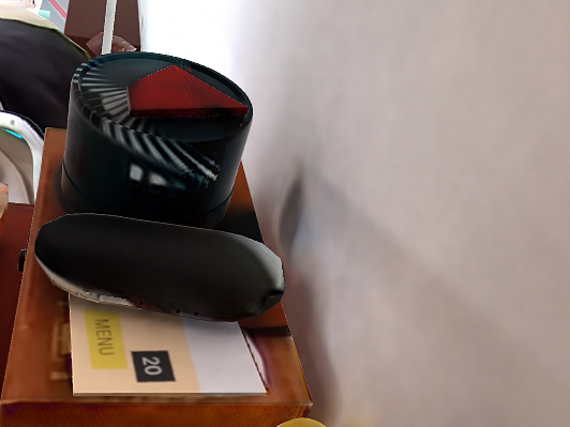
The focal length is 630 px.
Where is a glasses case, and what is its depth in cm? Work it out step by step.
Position in the image: (178, 254)
Opposite edges: (34, 246), (284, 287)
Span in the image = √((284 - 34)² + (287 - 246)²) = 253 px
Actual span ≈ 14.5 cm
Distance from the camera = focal length × actual span / span in the image = 630 × 14.5 / 253 = 36.1 cm
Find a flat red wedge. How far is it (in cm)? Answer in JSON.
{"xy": [164, 100], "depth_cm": 41.4}
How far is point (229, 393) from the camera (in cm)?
34.8
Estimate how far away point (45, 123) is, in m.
0.81
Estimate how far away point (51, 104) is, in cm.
84.7
